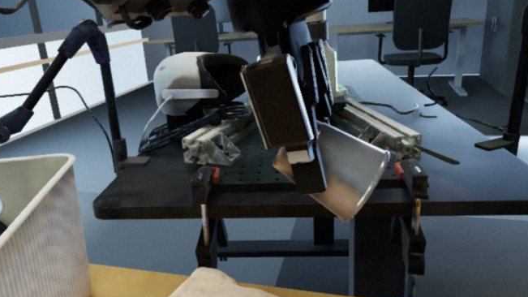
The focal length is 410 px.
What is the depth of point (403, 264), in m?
0.653
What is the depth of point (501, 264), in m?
1.690
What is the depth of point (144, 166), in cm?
68.2
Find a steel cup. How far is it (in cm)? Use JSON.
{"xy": [351, 178], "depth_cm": 29.4}
